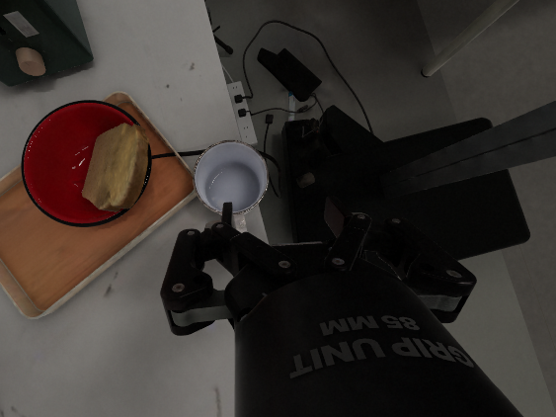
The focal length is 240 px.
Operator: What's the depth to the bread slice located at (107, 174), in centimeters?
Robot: 24.7
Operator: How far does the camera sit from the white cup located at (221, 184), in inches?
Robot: 13.4
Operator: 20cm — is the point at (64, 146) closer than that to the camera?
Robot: Nope.
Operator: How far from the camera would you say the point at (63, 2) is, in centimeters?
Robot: 27.8
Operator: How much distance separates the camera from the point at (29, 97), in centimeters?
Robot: 30.4
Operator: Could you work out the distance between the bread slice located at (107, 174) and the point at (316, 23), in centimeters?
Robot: 107.8
